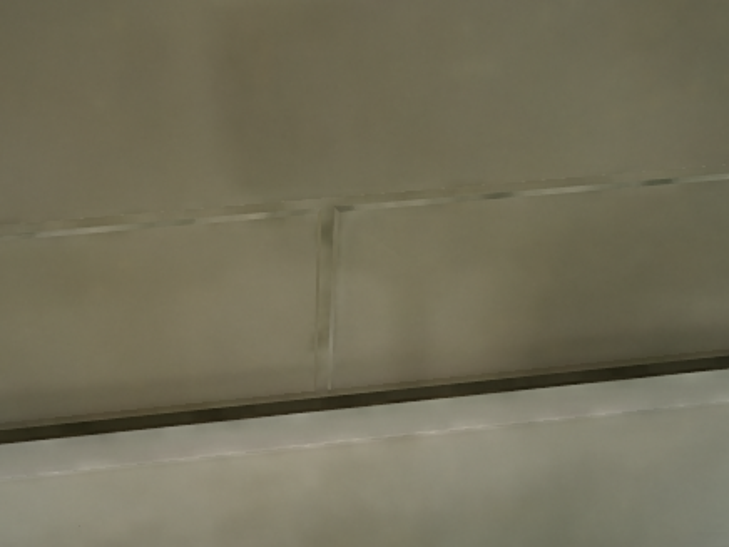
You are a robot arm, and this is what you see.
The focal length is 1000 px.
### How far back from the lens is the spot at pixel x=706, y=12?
About 217 mm

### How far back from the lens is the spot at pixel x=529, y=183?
About 247 mm

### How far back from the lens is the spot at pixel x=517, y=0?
About 207 mm

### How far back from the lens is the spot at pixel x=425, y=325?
About 279 mm

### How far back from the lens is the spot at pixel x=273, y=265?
About 251 mm

